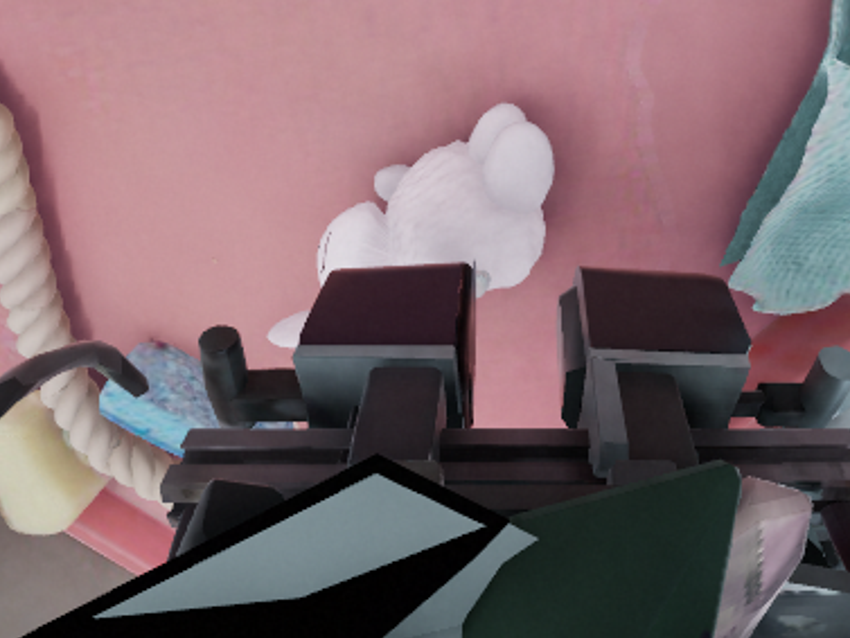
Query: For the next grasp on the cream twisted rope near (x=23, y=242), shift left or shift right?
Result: left
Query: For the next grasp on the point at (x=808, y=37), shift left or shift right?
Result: right
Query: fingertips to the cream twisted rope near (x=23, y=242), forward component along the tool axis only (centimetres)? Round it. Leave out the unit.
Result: 8
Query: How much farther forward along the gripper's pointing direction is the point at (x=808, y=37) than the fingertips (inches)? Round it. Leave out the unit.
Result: 2
